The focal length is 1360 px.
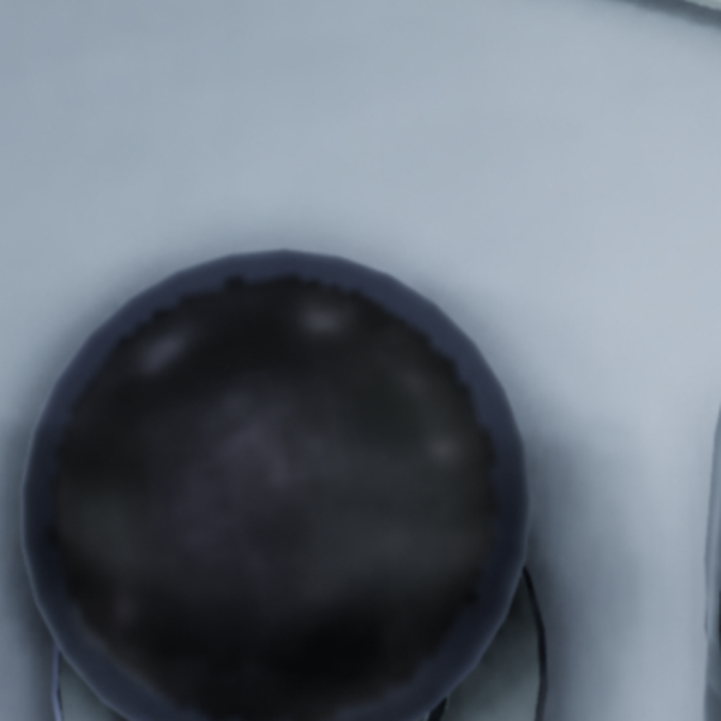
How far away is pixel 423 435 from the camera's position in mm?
84

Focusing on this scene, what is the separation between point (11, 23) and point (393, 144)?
0.031m

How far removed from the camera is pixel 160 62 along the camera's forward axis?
10.3 centimetres

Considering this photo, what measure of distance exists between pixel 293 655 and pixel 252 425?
0.045ft

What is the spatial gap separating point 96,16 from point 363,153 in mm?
23

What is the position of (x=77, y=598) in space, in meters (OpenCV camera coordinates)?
(-0.017, 0.014, 0.083)

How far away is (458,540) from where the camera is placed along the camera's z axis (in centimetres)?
8.3

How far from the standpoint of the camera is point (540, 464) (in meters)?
0.098

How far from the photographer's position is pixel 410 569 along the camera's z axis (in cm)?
8.2

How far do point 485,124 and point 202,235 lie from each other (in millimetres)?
23

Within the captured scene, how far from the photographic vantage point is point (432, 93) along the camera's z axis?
0.336ft

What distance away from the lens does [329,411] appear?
8.3 centimetres

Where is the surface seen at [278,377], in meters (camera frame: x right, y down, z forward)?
(-0.005, 0.001, 0.084)

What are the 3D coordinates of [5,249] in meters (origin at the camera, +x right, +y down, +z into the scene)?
(-0.026, -0.008, 0.100)

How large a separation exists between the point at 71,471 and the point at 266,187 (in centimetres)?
2.8

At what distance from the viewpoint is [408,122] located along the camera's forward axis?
4.01 inches

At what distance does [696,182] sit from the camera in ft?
0.332

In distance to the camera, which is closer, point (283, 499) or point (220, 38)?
point (283, 499)
